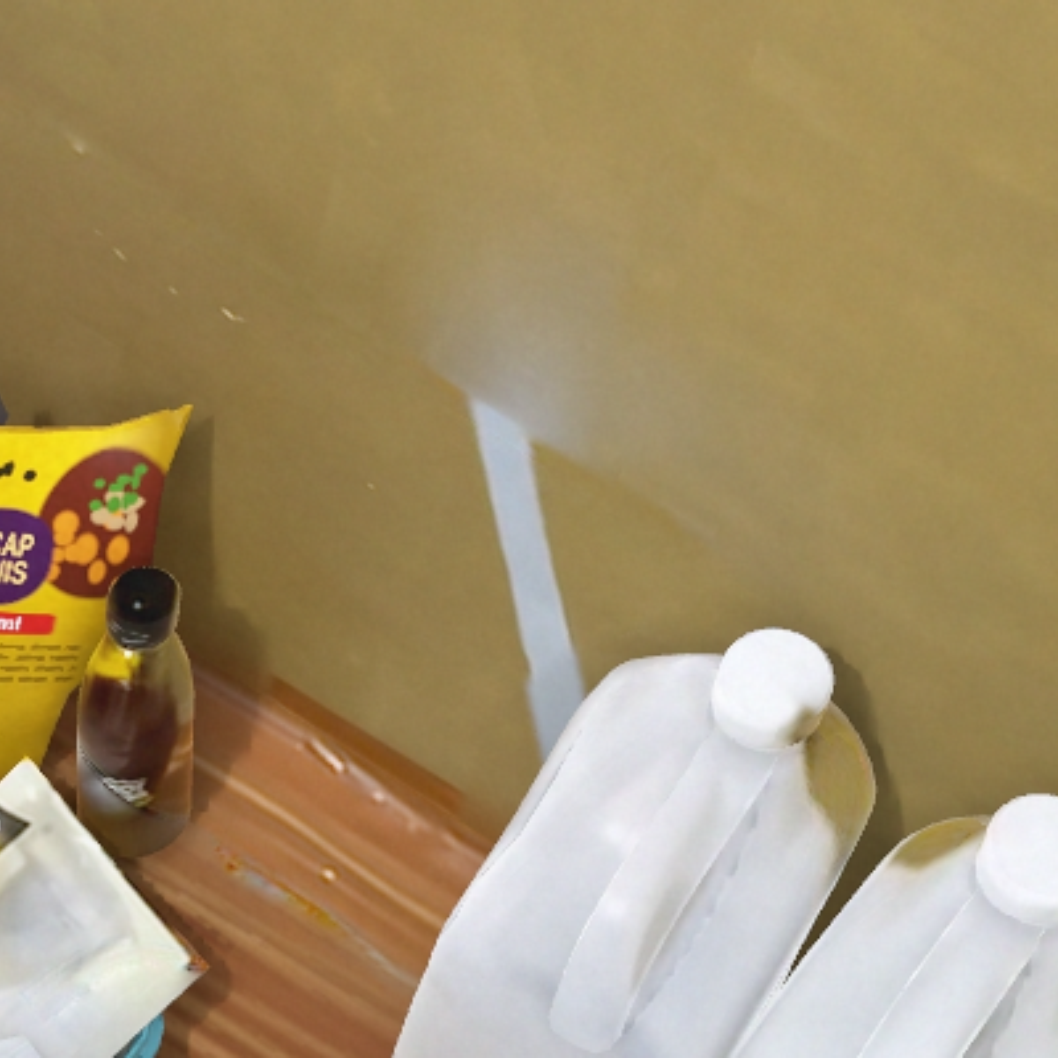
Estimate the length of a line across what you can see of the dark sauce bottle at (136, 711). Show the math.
True span ≈ 5.1 cm
Opposite edges: (79, 711), (193, 711)
Span in the image = 193 - 79 = 114 px
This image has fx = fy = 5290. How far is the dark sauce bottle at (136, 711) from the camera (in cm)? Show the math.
Depth = focal length * true span / span in the image = 5290 * 5.1 / 114 = 236.7 cm
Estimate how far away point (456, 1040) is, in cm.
219.3
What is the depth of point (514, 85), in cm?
204.3
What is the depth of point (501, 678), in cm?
236.5
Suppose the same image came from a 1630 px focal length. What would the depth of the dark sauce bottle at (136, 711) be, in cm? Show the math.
Depth = focal length * true span / span in the image = 1630 * 5.1 / 114 = 72.9 cm
